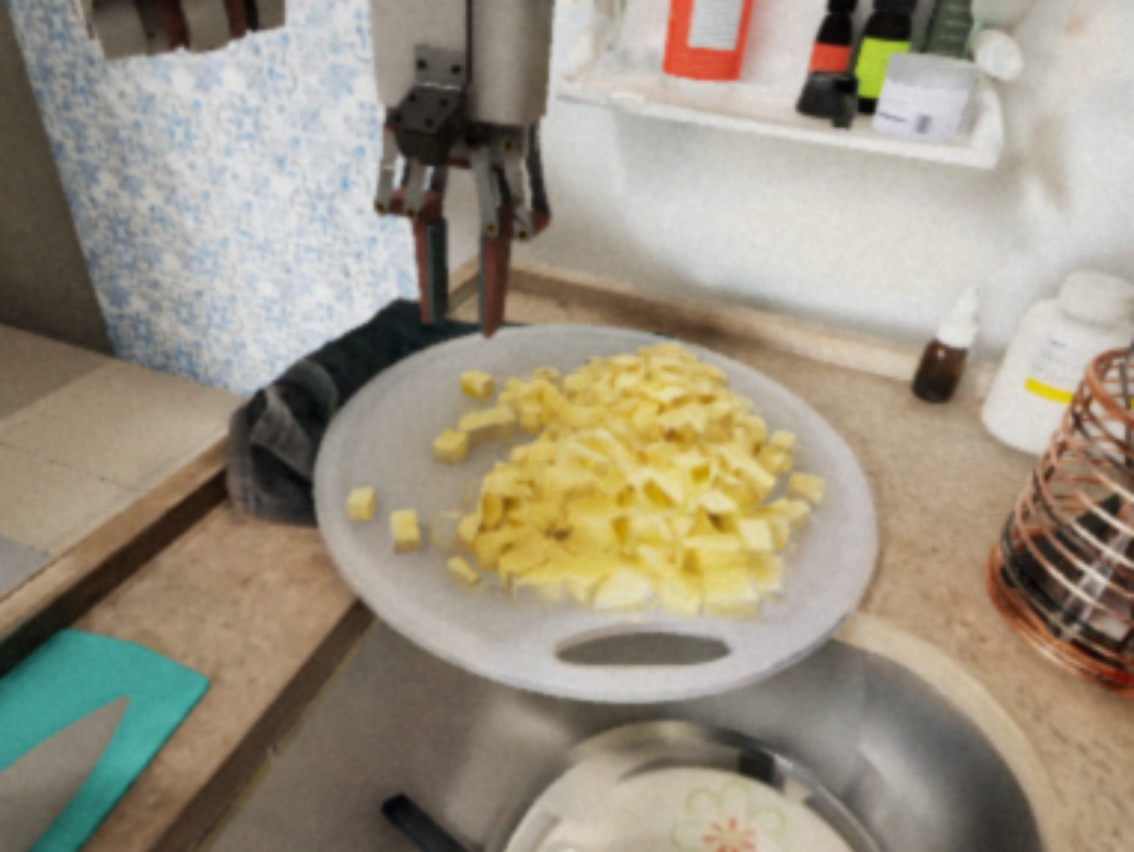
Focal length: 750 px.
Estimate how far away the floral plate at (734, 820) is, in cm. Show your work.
Actual size ≈ 19.5 cm
Opposite edges: (493, 834), (872, 834)
Size in pixels = 872 - 493 = 379 px
Distance from the camera = focal length · actual size / size in pixels = 750 · 19.5 / 379 = 38.6 cm
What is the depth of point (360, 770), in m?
0.394
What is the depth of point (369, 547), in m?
0.374
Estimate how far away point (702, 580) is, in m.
0.363
